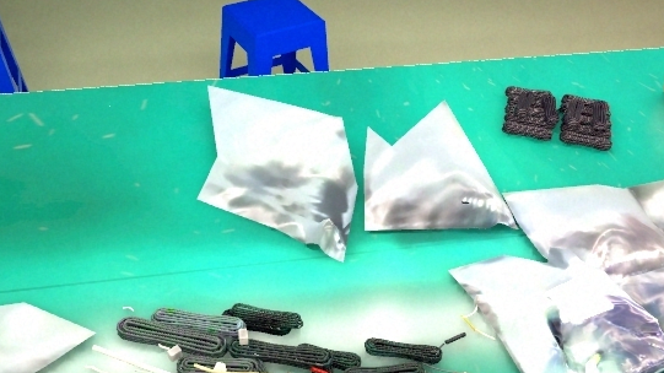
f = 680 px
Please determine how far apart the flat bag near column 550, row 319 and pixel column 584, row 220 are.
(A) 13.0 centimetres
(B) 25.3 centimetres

(B)

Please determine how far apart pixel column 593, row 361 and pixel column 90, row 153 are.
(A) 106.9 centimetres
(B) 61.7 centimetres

(A)

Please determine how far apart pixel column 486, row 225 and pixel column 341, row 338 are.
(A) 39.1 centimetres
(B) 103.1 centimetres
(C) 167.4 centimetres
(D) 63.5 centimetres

(A)

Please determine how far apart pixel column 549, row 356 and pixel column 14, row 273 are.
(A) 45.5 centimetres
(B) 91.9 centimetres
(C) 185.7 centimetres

(B)

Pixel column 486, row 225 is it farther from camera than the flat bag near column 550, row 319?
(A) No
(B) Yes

(B)

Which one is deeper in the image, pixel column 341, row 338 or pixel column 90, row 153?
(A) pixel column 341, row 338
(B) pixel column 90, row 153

(B)

